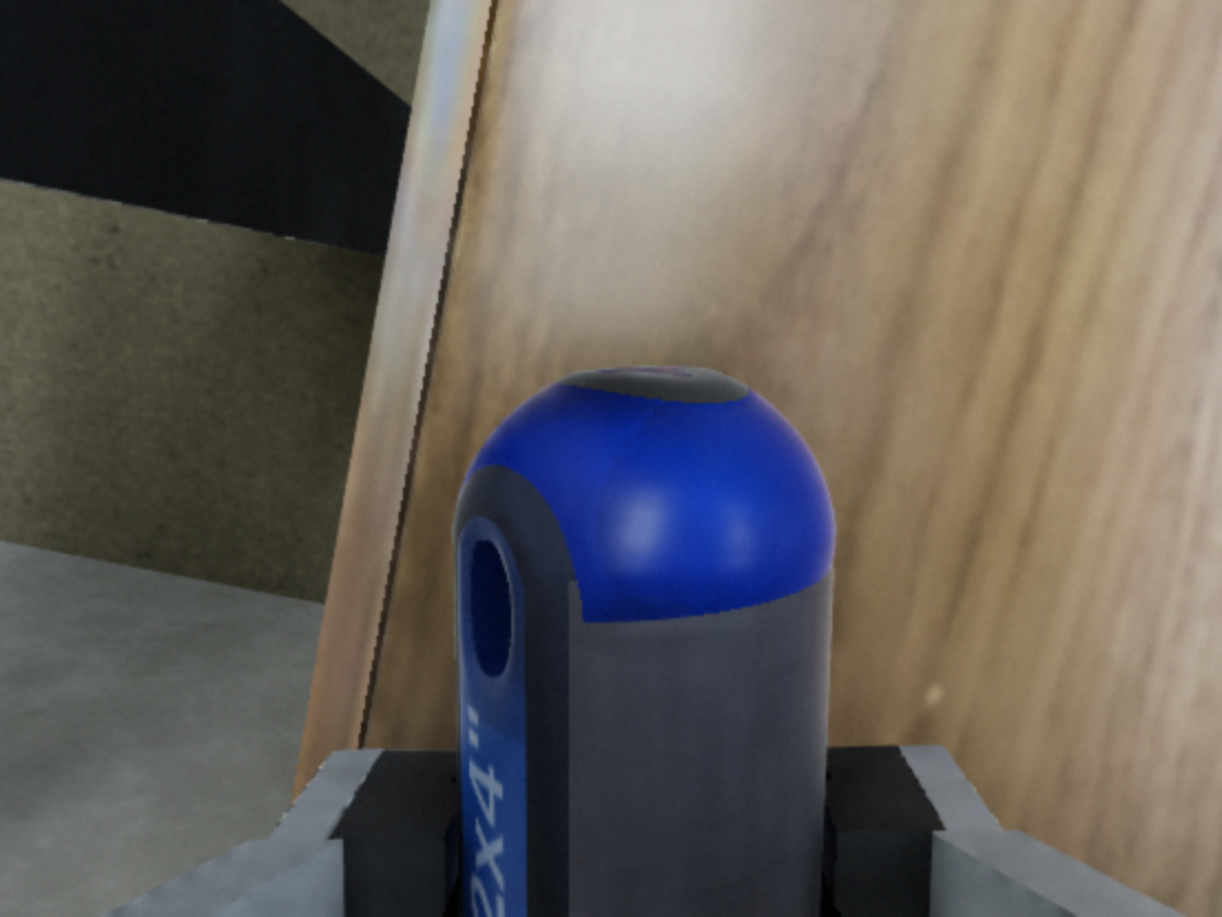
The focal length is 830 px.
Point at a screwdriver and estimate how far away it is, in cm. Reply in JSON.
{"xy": [587, 687], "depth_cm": 6.0}
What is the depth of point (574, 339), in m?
0.107
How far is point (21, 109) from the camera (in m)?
0.330
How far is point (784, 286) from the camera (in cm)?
10.7
